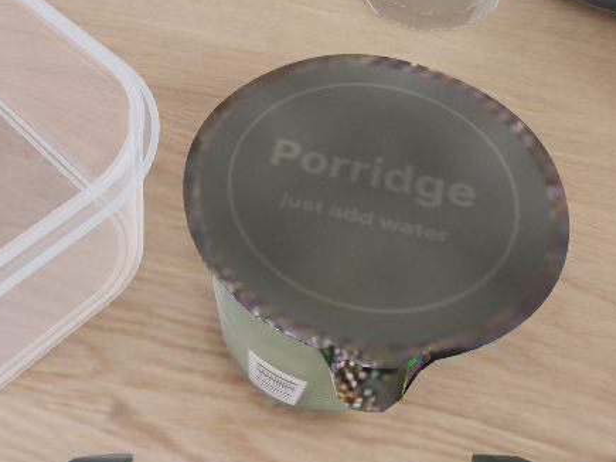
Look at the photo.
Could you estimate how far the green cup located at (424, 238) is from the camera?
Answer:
0.14 meters
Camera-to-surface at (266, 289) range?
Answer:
0.13 meters
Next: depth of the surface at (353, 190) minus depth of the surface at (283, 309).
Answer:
0.02 meters
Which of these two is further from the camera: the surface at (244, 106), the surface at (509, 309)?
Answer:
the surface at (244, 106)
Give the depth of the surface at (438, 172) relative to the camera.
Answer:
0.15 meters
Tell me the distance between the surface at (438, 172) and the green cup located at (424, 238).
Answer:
0.02 meters
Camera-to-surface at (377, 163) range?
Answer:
0.15 meters
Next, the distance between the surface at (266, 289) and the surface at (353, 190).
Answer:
0.04 meters
